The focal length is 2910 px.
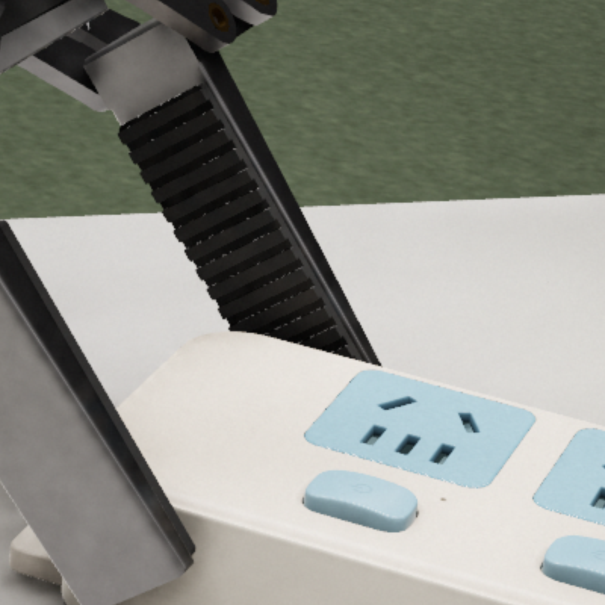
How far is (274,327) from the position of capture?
54.4 cm

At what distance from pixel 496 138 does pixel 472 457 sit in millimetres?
2009

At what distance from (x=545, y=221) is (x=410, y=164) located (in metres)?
1.748

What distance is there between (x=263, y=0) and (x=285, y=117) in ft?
6.355

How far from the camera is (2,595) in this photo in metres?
0.498

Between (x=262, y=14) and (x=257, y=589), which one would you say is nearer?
(x=257, y=589)

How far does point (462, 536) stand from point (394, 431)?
0.036 metres

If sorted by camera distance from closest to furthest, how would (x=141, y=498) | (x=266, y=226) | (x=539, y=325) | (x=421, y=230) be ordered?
(x=141, y=498), (x=266, y=226), (x=539, y=325), (x=421, y=230)

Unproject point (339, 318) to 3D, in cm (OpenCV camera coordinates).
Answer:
(0.7, 0.3, 54.0)

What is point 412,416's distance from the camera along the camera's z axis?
20.16 inches

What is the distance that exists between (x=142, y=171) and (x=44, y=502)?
0.091m

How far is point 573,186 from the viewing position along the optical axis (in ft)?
7.928

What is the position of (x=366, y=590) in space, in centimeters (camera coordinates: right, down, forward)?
(1.0, 4.6, 46.8)

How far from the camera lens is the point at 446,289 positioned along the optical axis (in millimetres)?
635

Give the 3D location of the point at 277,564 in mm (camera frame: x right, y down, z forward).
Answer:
(-4, 43, 473)

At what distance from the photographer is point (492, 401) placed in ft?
1.709

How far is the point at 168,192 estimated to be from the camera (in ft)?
1.776

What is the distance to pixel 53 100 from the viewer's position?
2.460m

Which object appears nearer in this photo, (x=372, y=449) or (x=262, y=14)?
(x=372, y=449)

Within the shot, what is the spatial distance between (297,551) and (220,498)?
1.7 centimetres

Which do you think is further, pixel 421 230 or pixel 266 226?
pixel 421 230

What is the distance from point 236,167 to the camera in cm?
53.5

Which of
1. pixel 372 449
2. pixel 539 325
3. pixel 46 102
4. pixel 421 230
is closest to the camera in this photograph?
pixel 372 449
